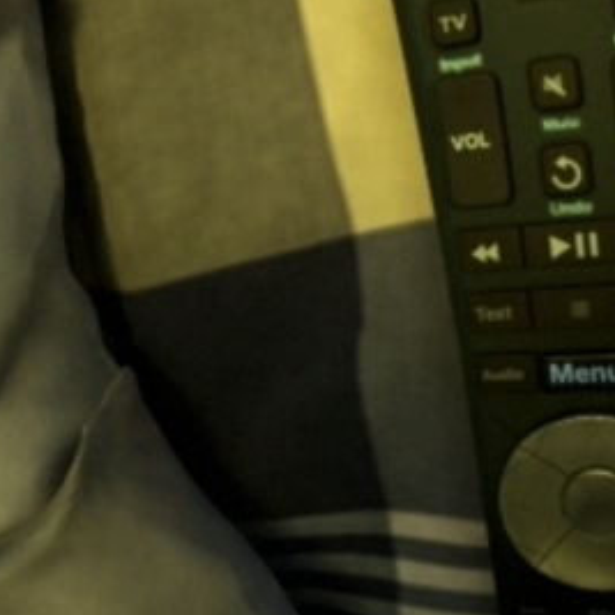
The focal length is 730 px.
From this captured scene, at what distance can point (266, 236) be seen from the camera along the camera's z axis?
0.149 metres

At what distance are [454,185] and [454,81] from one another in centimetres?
1.5

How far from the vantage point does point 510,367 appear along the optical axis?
0.109 metres

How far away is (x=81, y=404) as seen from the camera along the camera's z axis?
14.7cm

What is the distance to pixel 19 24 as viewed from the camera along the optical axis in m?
0.146

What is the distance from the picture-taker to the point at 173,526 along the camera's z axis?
0.459ft

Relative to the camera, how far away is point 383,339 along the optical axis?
13.9 centimetres

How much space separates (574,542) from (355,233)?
72 mm

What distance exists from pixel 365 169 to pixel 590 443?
65 millimetres

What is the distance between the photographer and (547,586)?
4.60 inches

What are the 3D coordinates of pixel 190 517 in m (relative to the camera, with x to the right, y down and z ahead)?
(-0.025, 0.042, 0.146)

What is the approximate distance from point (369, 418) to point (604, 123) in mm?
75

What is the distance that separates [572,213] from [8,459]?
0.111m

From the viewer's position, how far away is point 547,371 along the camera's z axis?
105 millimetres

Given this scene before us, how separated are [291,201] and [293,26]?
35mm

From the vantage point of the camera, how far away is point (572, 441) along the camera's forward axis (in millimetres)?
107

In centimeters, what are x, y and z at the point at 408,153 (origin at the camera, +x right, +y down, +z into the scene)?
(1.8, -2.8, 13.2)

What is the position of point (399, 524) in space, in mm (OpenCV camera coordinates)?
(19, 46, 149)
